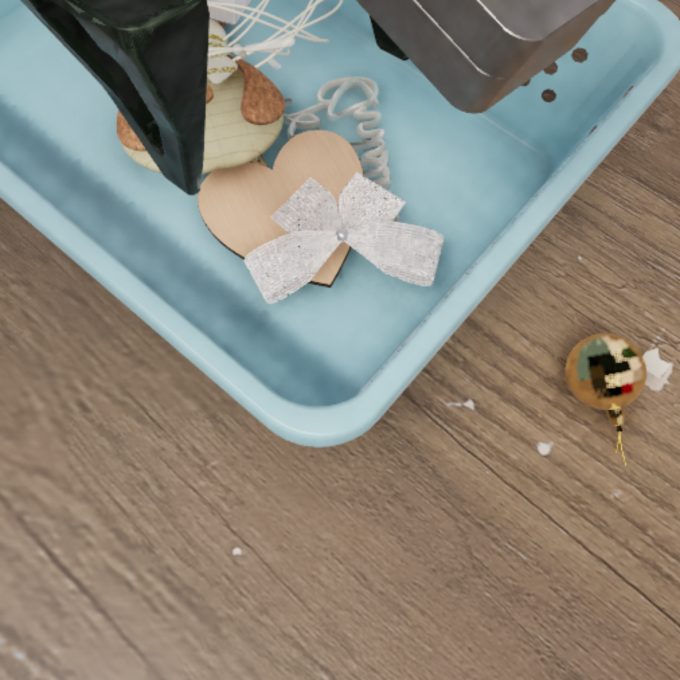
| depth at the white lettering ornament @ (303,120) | 35.0 cm. |
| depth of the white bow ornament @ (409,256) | 30.1 cm. |
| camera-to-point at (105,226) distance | 32.4 cm. |
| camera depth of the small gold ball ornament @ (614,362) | 28.3 cm. |
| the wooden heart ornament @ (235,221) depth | 32.3 cm. |
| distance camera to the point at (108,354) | 30.3 cm. |
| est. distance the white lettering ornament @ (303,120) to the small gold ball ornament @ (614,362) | 17.9 cm. |
